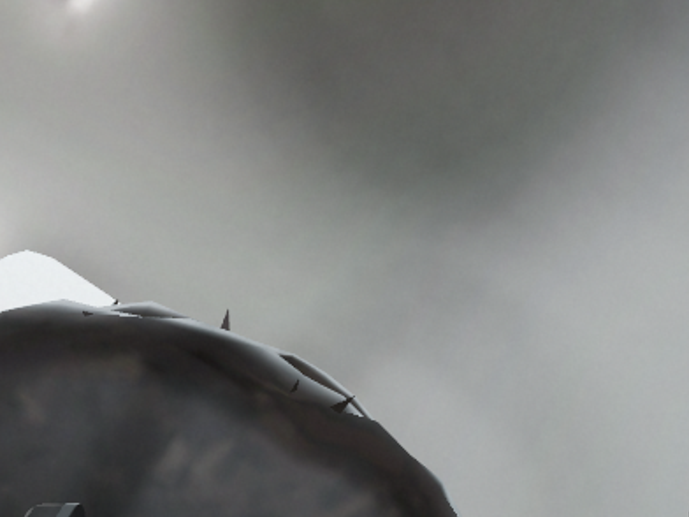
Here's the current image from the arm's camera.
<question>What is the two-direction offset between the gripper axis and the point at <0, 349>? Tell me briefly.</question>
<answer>Jog 76 millimeters left and 11 millimeters up.</answer>
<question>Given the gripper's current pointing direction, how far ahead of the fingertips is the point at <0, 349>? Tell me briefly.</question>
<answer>43 millimeters from the fingertips.</answer>
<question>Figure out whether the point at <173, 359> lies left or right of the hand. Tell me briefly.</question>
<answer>Left!</answer>
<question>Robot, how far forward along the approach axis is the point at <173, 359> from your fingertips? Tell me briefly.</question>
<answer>44 millimeters more.</answer>
